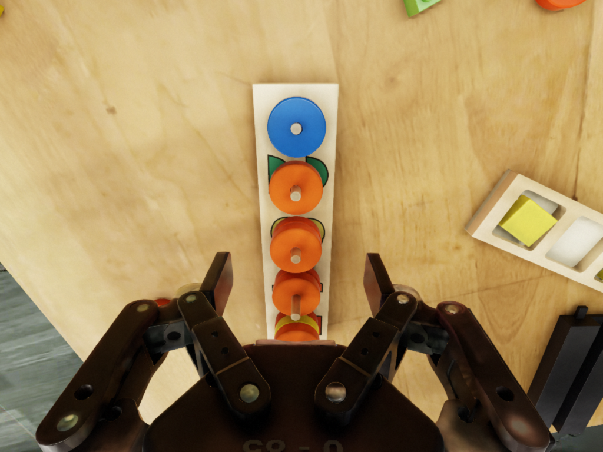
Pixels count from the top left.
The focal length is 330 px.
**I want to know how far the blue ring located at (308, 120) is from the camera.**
Roughly 0.199 m from the viewpoint.

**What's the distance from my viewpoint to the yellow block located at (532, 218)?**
Its depth is about 0.238 m.

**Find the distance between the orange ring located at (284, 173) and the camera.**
0.214 m from the camera.

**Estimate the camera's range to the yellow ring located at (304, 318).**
That's 0.261 m.

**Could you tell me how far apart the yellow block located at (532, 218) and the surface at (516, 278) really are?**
About 0.067 m.

